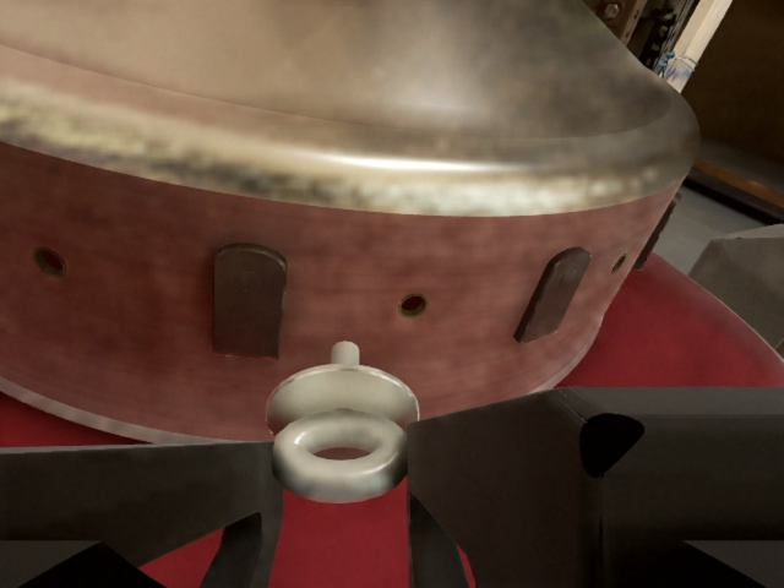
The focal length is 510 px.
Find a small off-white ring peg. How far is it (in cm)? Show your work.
Location: (324, 446)
Endpoints: (275, 478), (407, 386)
Apparent size = sqrt((407 - 275)**2 + (478 - 386)**2) = 161 px
Real size ~ 2.6 cm
Distance = focal length * real size / apparent size = 510 * 2.6 / 161 = 8.2 cm
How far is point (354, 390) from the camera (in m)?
0.086
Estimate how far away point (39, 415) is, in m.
0.150
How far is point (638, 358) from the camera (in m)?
0.228
